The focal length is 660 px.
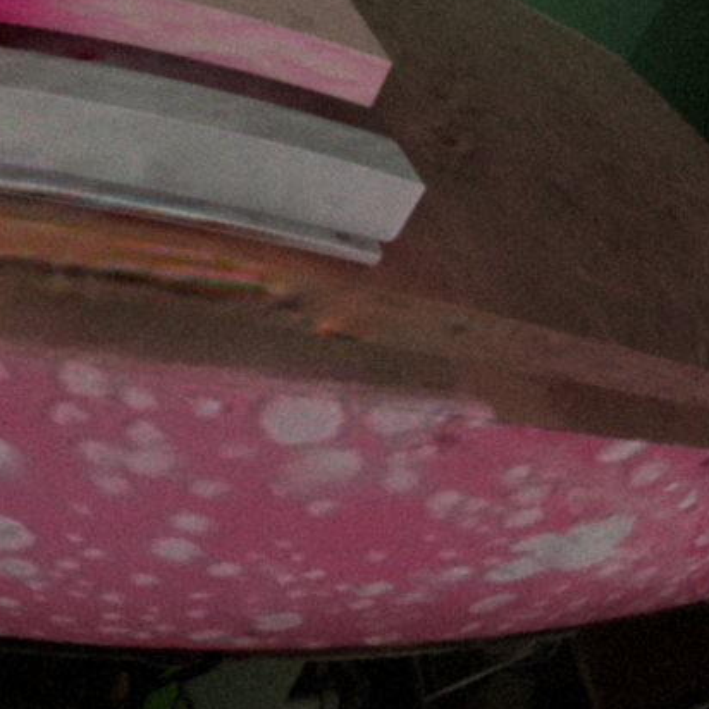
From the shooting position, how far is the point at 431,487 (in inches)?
6.60

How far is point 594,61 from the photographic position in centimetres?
49.9

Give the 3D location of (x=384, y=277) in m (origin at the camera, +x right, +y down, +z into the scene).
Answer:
(0.006, -0.016, 0.137)

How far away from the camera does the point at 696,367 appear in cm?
18.6

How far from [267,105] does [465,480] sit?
10.4cm

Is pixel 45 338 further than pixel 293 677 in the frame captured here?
No

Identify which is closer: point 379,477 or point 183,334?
point 183,334

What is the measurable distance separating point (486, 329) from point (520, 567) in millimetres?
124

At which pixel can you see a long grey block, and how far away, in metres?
[6,110], 0.096 metres

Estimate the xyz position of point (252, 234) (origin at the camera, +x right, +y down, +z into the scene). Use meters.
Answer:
(-0.019, -0.023, 0.124)

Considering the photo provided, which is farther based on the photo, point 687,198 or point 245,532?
point 687,198

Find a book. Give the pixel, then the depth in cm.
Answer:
(279, 16), 15.5 cm

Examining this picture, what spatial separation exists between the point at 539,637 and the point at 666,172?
1.285 feet

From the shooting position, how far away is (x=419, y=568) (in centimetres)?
21.5

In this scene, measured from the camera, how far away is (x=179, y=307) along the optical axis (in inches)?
4.98

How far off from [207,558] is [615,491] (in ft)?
0.42

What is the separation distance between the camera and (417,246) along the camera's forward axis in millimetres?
152

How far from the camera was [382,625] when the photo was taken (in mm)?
264

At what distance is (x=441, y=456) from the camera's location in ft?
0.51
